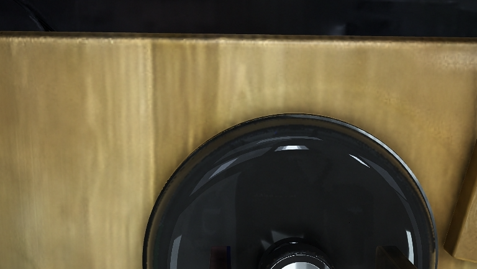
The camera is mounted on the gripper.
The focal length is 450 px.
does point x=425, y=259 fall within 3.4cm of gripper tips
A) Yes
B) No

B) No

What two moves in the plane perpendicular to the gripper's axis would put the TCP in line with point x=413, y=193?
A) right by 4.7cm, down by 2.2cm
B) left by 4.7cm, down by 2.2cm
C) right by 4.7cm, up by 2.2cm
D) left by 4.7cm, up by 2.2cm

C) right by 4.7cm, up by 2.2cm

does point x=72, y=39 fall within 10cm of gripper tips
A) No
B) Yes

A) No

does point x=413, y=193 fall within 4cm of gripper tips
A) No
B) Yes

A) No

